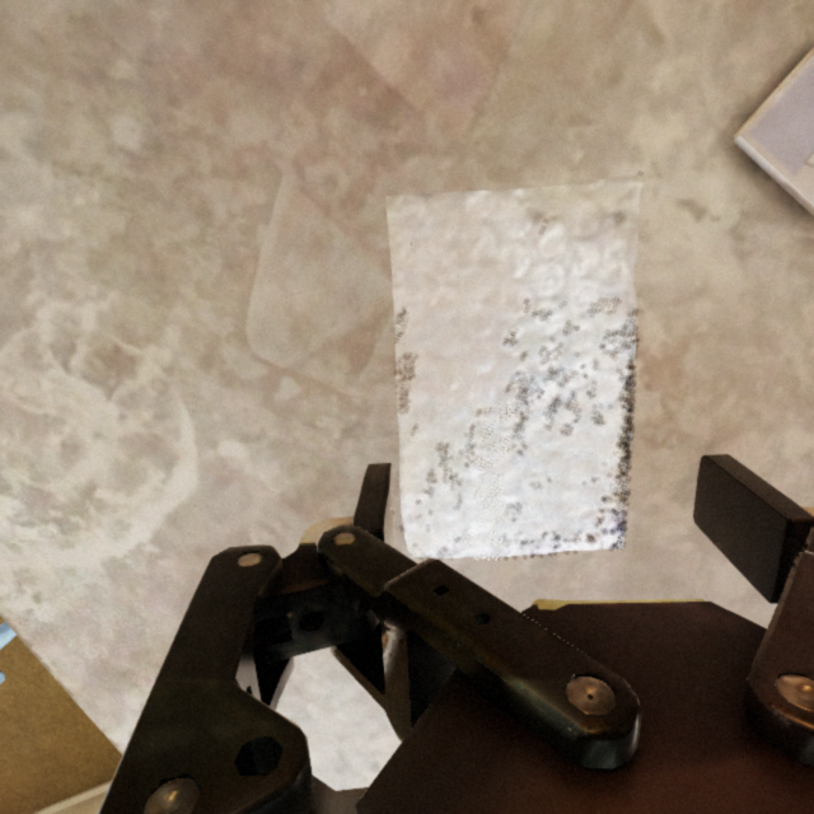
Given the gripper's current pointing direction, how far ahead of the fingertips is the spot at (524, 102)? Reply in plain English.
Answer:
3.1 centimetres or so.
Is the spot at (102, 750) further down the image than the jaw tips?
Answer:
Yes.
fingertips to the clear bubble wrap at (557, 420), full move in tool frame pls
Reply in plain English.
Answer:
You'd move 1.0 centimetres to the right, 1.1 centimetres up and 1.6 centimetres forward.
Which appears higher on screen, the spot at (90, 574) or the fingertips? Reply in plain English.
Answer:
In the photo, the fingertips appear higher than the spot at (90, 574).
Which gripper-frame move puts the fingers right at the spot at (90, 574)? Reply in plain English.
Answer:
16.9 centimetres to the left, 6.2 centimetres down and 2.7 centimetres forward.
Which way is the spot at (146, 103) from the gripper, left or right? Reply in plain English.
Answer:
That's left.
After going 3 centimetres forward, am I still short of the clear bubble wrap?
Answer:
no
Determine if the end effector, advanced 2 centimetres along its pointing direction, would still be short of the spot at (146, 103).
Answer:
yes
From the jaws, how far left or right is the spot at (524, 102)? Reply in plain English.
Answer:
Should be 0.5 centimetres to the left.
